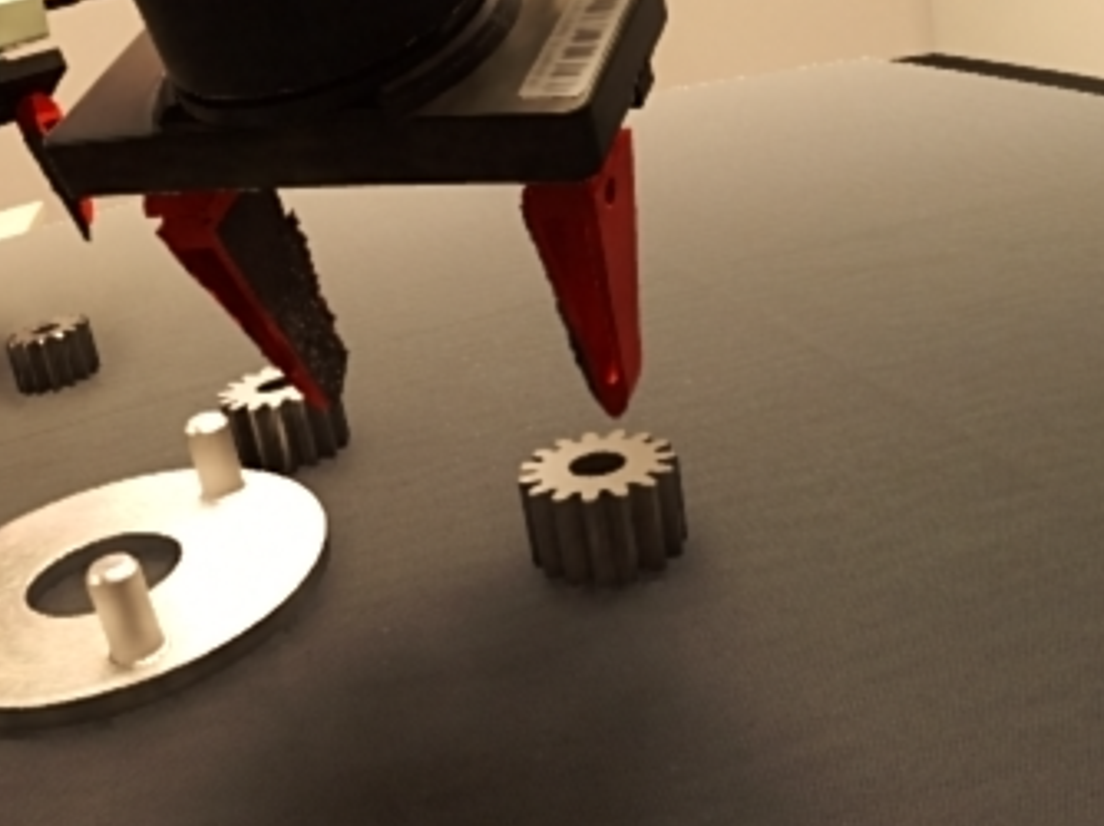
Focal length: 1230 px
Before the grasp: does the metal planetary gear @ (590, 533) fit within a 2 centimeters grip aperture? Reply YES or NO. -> NO
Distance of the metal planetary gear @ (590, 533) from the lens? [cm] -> 30.7 centimeters
